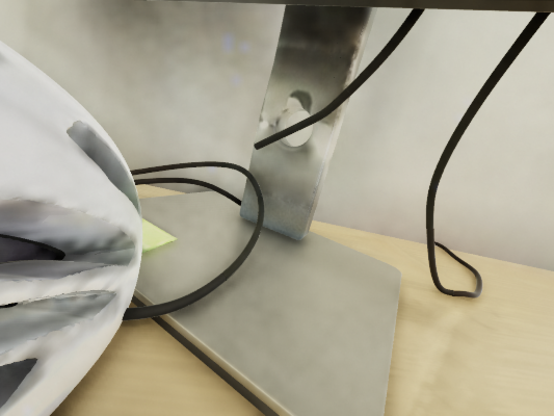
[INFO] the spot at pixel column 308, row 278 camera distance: 180mm.
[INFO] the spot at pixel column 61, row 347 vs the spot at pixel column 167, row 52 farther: The spot at pixel column 167, row 52.
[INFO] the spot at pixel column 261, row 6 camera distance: 282mm.
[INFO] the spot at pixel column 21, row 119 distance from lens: 58mm.
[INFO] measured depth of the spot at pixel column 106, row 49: 278mm.
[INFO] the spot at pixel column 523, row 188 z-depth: 384mm.
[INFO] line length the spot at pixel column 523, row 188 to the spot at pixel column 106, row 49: 583mm.
